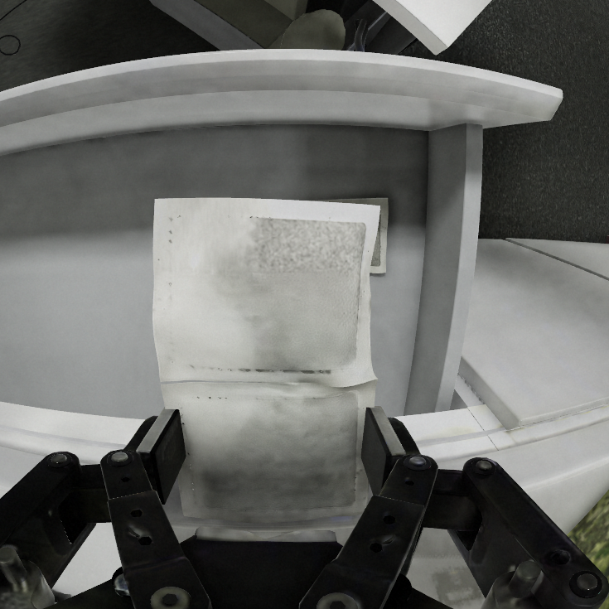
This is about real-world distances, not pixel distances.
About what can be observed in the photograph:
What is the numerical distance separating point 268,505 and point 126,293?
23.8cm

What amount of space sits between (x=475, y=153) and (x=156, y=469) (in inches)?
9.90

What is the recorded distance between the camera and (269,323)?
0.119 m

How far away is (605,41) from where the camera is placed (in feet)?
2.699

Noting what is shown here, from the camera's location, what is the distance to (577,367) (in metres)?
0.278

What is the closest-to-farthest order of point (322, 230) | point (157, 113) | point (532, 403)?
point (322, 230) → point (157, 113) → point (532, 403)

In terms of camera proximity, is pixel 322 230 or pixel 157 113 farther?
pixel 157 113

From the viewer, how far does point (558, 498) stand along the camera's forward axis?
0.171 m

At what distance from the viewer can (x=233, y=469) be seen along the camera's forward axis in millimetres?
131

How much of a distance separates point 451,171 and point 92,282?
1.021 ft

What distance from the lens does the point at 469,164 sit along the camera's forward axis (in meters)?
0.224

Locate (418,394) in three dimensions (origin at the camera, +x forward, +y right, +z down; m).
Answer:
(0.328, 0.105, 0.083)

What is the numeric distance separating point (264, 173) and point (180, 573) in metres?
0.274

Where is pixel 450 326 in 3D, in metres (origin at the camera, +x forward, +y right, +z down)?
(0.265, 0.108, 0.017)

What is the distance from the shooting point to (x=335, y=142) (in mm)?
275

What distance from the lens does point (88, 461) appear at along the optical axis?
203 mm

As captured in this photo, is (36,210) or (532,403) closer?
(532,403)
